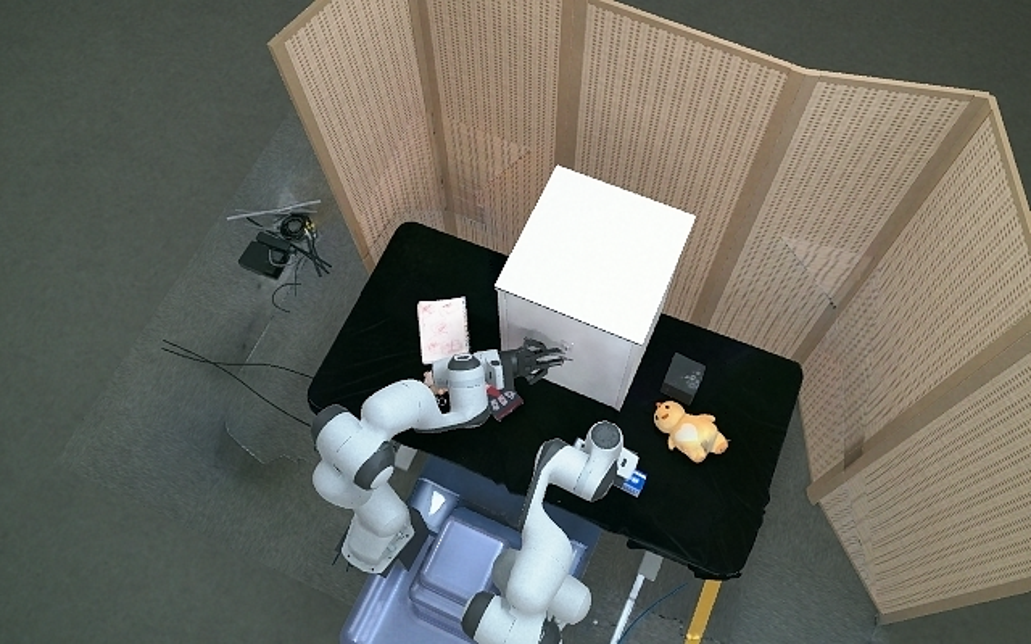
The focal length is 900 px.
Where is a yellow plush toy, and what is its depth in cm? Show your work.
Pixel: (696, 430)
Opposite edges: (654, 420), (728, 447)
Apparent size = √((728 - 654)² + (447 - 420)²) = 79 px
True size ≈ 22.8 cm
Distance = focal length · true size / apparent size = 900 · 22.8 / 79 = 259.7 cm
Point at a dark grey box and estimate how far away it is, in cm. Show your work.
Pixel: (680, 387)
Opposite edges: (674, 397), (691, 360)
Apparent size = √((691 - 674)² + (397 - 360)²) = 41 px
True size ≈ 12.3 cm
Distance = focal length · true size / apparent size = 900 · 12.3 / 41 = 270.0 cm
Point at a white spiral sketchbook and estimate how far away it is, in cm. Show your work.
Pixel: (450, 319)
Opposite edges: (420, 332), (468, 328)
Apparent size = √((468 - 420)² + (332 - 328)²) = 48 px
True size ≈ 15.2 cm
Distance = focal length · true size / apparent size = 900 · 15.2 / 48 = 285.0 cm
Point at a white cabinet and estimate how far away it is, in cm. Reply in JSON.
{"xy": [579, 280], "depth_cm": 228.3}
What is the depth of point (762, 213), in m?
2.610
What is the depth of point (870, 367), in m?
2.761
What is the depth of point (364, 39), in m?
2.403
